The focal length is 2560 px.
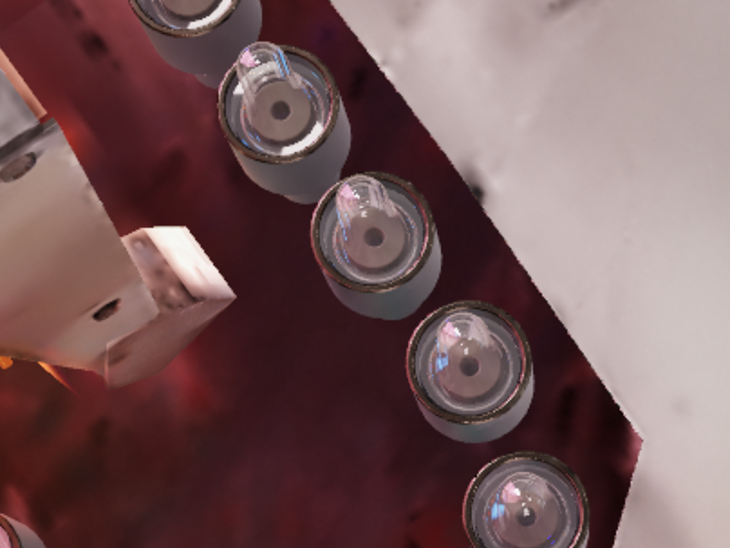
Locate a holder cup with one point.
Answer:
(427,266)

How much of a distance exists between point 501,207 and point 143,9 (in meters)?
0.137

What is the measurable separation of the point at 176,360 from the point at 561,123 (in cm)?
15.8

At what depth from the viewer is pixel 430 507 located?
87.8 cm

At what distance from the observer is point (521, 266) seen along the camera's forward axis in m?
0.892

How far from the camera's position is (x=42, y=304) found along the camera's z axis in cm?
70.1

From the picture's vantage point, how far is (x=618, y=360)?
33.53 inches

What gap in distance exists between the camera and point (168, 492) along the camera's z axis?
2.909 ft

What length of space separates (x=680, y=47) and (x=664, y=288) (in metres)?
0.082

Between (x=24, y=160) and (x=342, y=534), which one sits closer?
(x=24, y=160)

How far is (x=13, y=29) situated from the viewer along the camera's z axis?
3.032ft

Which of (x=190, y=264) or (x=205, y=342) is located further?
(x=205, y=342)

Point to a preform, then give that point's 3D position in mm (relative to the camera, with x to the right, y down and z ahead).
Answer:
(508, 503), at (42, 66, 740)

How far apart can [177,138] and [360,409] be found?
0.387 feet

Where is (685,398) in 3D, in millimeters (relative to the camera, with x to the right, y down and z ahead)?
(106, 41, 848)

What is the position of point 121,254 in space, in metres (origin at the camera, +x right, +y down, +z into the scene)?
(-0.067, -0.005, 0.707)

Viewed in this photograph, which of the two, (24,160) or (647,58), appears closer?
(24,160)

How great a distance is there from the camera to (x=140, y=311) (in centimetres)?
78.6

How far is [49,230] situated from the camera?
0.639 metres
